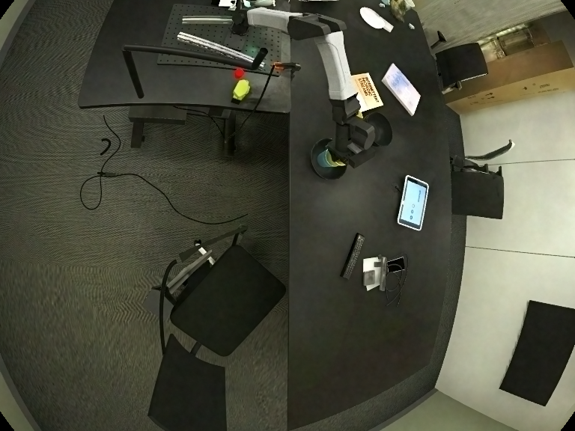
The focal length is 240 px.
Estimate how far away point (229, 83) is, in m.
0.711
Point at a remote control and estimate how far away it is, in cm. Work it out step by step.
Location: (350, 257)
Endpoints: (344, 278), (361, 234)
Apparent span = √((361 - 344)² + (278 - 234)²) = 47 px
True span ≈ 21.2 cm
Distance from the camera = focal length × true span / apparent span = 240 × 21.2 / 47 = 108.3 cm
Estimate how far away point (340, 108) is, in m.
0.589
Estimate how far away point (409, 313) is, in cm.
124.7
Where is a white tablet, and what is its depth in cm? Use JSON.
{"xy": [415, 190], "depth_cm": 114.1}
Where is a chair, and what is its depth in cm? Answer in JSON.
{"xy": [458, 82], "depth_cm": 157.4}
